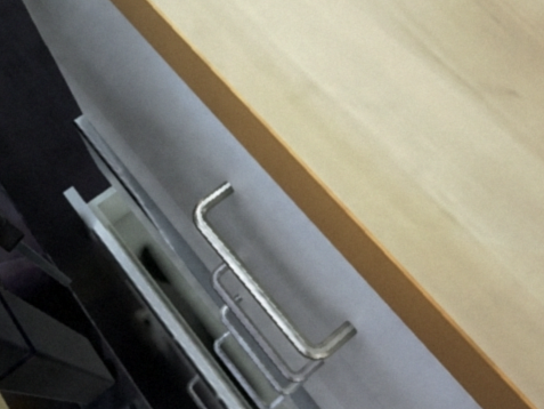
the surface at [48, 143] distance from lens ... 116.7 centimetres.
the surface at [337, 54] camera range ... 21.7 centimetres.
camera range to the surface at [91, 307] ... 104.8 centimetres.
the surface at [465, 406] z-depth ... 23.1 centimetres.
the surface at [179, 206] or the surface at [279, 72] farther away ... The surface at [179, 206].
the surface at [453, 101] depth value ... 21.1 centimetres.
